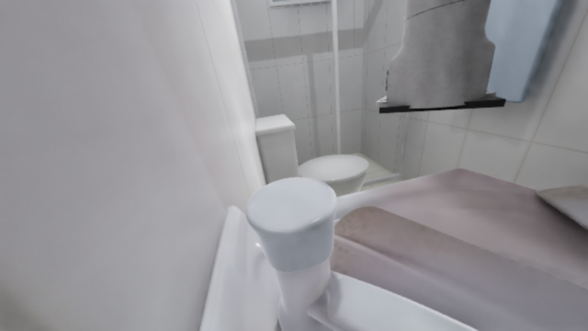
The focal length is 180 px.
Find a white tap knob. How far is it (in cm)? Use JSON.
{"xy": [309, 220], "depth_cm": 6.5}
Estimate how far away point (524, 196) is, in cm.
16.8
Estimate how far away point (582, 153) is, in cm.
69.3
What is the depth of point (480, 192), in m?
0.18
